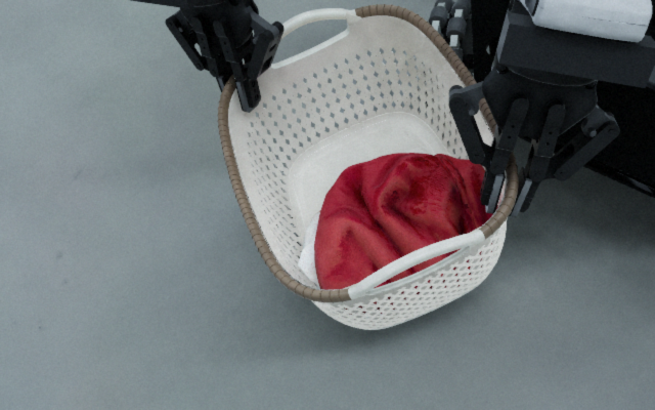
Give the depth of pixel x=53, y=16 relative to the camera. Tell me briefly.
Close to 1.185 metres.

Looking at this photo, what's the depth of the laundry basket at x=234, y=127? Tell me briefly.
Looks like 0.669 metres.

Could you estimate how far pixel x=220, y=125 is from the camera? Tell me briefly.
Somewhere near 0.648 metres.

Say how much deeper pixel x=68, y=374 sits than pixel x=653, y=73. Tell me briefly.
Pixel x=68, y=374 is farther by 0.186 metres.

Taking depth into account, what's the distance between pixel x=68, y=374 and the laundry basket at x=234, y=127? Tell me briefly.
Looks like 0.380 metres.

I'm trying to tell which is farther from the camera, pixel x=62, y=126 or pixel x=409, y=240. Tell me briefly.
Pixel x=62, y=126 sits farther back.

